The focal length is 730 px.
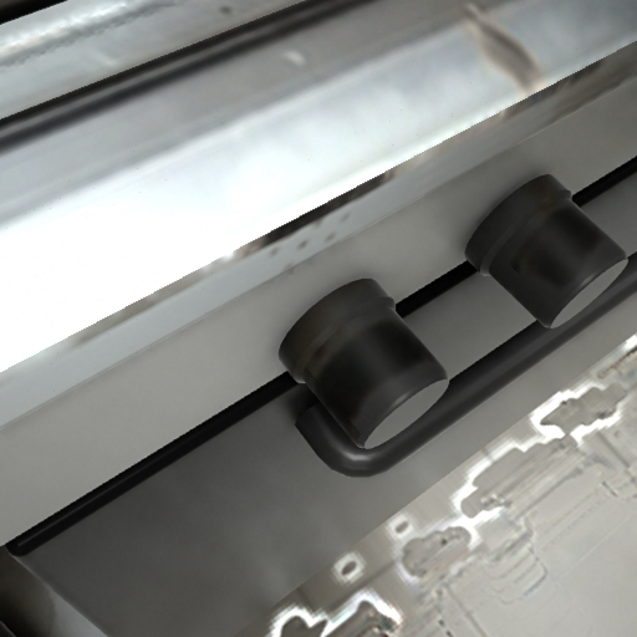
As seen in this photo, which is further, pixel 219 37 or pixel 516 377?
pixel 516 377

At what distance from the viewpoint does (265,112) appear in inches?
5.86

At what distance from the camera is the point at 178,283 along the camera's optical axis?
14.0cm

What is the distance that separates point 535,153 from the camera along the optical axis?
0.230 meters

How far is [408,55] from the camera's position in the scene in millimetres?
163

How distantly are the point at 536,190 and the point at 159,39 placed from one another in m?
0.129

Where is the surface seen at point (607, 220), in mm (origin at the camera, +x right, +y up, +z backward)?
(140, 47, -352)

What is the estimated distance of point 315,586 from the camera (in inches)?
37.73

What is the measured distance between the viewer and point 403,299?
26.8cm

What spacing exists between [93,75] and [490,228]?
0.133 metres

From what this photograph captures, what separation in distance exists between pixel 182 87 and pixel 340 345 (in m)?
0.086

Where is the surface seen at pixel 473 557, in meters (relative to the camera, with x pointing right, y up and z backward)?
(0.212, -0.327, -0.997)

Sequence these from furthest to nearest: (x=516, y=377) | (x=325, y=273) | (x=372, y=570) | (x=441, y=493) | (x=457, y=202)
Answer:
(x=441, y=493) > (x=372, y=570) > (x=516, y=377) > (x=457, y=202) > (x=325, y=273)

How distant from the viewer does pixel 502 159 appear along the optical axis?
0.217m

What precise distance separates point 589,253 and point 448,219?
0.046m

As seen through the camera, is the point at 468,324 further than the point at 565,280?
Yes

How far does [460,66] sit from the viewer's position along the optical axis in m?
0.168
